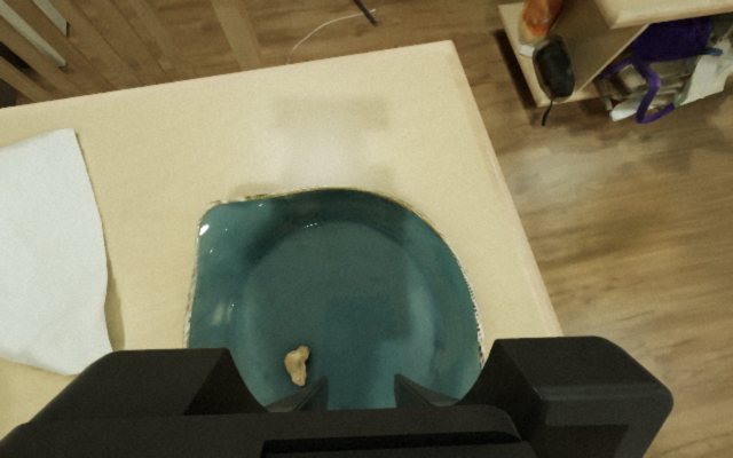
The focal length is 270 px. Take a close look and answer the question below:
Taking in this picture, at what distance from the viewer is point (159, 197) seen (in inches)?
8.85

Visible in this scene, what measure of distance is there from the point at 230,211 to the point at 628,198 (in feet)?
4.704

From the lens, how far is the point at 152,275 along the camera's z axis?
0.685ft

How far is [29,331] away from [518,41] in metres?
1.501

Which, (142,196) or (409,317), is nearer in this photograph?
(409,317)

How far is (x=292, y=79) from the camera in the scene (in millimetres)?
258

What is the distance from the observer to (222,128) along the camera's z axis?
0.243 meters

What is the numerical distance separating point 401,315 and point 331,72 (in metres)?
0.228

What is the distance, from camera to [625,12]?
74.1 centimetres

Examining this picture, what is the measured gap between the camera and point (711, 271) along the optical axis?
39.66 inches

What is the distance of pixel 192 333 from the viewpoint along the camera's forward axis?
168 mm

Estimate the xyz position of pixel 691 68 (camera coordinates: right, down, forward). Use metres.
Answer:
(1.226, -0.608, 1.036)

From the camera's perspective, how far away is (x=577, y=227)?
3.407 feet

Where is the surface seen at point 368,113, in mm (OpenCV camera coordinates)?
(2, -105, 251)

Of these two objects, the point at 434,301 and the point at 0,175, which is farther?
the point at 0,175

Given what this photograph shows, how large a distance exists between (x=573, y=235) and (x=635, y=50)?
2.208 feet

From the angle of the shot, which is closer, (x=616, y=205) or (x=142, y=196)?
(x=142, y=196)
